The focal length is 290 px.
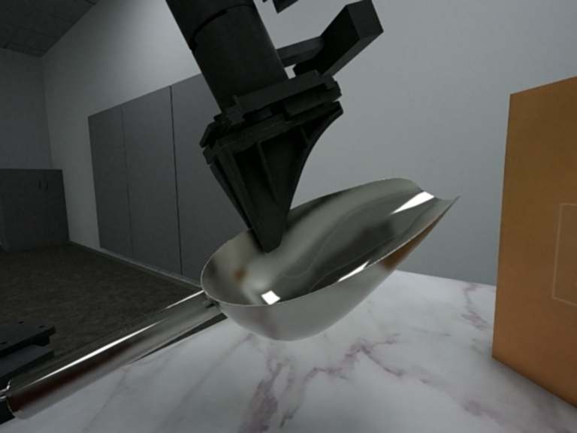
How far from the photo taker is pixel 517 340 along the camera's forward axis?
0.289 metres

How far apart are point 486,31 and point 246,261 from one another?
1.368 m

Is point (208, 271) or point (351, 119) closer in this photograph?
point (208, 271)

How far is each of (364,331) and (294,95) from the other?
0.300 metres

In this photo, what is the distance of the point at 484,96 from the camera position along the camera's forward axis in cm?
111.6

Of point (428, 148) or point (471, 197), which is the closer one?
point (471, 197)

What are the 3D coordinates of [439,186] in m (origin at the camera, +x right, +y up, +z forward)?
(0.638, 0.129, 1.244)

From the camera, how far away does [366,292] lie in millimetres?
151

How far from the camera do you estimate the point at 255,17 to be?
20.0cm

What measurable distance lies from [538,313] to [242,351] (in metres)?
0.295

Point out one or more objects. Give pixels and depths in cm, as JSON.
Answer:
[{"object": "shiny metal scoop", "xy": [264, 301], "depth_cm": 20.6}]

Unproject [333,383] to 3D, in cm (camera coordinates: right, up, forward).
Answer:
(4.3, -15.8, 27.9)

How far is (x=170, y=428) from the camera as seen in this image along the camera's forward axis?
0.230 metres

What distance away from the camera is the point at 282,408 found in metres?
0.249

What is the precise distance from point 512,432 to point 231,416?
0.714 feet

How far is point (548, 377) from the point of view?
26.4 centimetres

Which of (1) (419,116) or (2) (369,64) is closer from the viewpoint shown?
(1) (419,116)

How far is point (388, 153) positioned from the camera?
1362 millimetres
